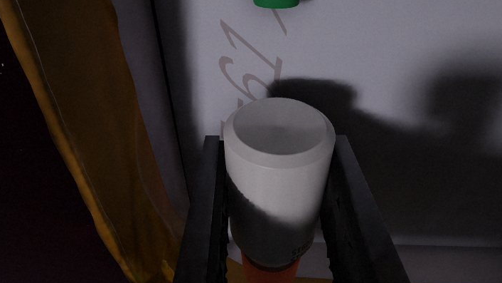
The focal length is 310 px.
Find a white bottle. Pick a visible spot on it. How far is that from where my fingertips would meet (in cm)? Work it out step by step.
Where the fingertips would meet: at (273, 165), depth ≈ 9.6 cm
White bottle: at (269, 189), depth ≈ 7.1 cm
Ahead = object depth - fingertip depth = 7.1 - 9.6 = -2.5 cm
Right of the fingertips ≈ -0.3 cm
Down from the fingertips ≈ 0.2 cm
Straight-line distance = √(ahead² + right² + down²) = √((-2.5)² + (-0.3)² + 0.2²) = 2.5 cm
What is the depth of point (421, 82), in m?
0.100
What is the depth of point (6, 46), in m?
0.100
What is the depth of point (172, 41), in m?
0.095
